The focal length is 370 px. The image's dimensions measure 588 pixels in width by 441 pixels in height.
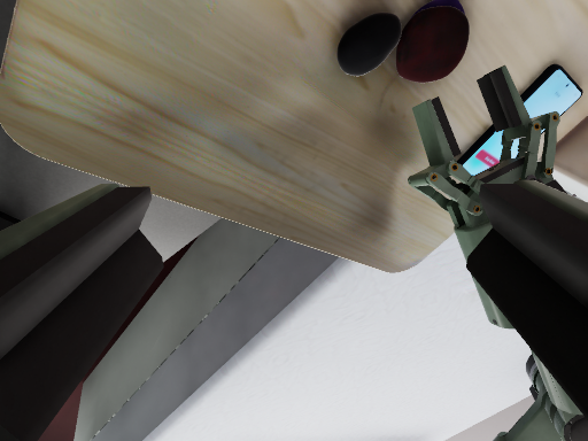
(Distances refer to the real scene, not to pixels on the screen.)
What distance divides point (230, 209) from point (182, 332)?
3.028 ft

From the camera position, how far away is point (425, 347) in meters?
1.184

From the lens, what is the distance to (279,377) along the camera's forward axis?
1067 millimetres

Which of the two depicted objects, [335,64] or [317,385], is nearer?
[335,64]

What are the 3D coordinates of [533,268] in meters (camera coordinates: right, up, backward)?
(0.045, -0.009, -0.070)

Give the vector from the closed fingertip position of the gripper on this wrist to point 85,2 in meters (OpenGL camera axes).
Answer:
(-0.163, 0.162, -0.180)

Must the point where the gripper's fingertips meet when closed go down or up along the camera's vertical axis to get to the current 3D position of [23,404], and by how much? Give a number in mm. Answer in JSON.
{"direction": "down", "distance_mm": 28}

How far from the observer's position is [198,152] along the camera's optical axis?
0.389 meters

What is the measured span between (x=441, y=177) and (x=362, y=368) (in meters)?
1.020

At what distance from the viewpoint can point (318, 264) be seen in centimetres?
84.0

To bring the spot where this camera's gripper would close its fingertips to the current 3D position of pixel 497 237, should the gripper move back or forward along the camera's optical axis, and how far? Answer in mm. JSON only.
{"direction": "back", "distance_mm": 17}

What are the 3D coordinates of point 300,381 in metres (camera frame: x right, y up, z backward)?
(0.019, -0.492, -1.125)

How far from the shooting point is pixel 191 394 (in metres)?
1.069

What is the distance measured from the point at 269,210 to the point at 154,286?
4.025 feet

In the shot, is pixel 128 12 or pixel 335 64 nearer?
pixel 128 12

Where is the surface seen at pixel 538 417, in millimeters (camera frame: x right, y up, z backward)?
(255, -206, -385)

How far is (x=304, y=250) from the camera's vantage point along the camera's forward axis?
0.894 metres

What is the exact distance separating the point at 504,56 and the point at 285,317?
0.675 m

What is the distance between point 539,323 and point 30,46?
371mm

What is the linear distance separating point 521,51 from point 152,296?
152.0cm

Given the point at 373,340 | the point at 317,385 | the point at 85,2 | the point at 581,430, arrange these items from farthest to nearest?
the point at 317,385, the point at 373,340, the point at 581,430, the point at 85,2

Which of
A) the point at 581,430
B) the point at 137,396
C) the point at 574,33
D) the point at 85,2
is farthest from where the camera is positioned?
the point at 137,396

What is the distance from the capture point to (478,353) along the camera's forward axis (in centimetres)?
134.2

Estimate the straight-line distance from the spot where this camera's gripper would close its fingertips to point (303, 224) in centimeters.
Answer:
40.3

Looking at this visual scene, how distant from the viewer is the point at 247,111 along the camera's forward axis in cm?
37.2

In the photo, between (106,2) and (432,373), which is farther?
(432,373)

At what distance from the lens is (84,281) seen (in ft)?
0.221
